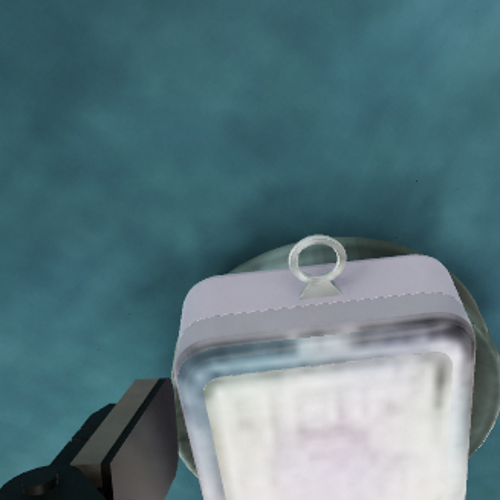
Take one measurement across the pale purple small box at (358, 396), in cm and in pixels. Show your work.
Real size ≈ 6.0 cm
Edges: (178, 396), (472, 396)
Size in the image = 472 - 178 = 294 px
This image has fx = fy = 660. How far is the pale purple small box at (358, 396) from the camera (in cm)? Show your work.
Distance from the camera = focal length · real size / size in the image = 660 · 6.0 / 294 = 13.5 cm
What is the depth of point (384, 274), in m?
0.142
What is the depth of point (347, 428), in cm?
14.0
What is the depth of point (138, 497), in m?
0.118
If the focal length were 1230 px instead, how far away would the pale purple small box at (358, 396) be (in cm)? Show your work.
Distance from the camera = focal length · real size / size in the image = 1230 · 6.0 / 294 = 25.1 cm
